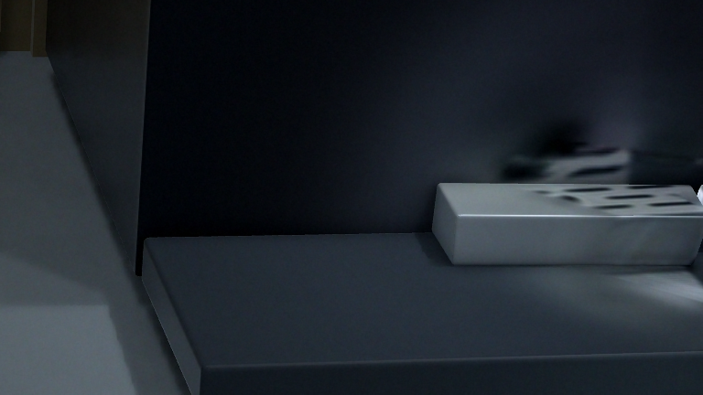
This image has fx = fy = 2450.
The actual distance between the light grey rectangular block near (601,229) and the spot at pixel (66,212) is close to 0.3 metres.
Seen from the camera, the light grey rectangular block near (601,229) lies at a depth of 1.3 metres.
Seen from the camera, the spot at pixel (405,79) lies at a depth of 1.3 metres.
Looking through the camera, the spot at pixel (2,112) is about 1.5 metres away.
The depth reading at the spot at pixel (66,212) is 1.4 metres.
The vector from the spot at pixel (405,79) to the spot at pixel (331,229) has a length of 0.1 metres.
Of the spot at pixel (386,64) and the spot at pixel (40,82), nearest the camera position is the spot at pixel (386,64).
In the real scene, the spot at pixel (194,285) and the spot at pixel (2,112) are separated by 0.4 metres, point to point.
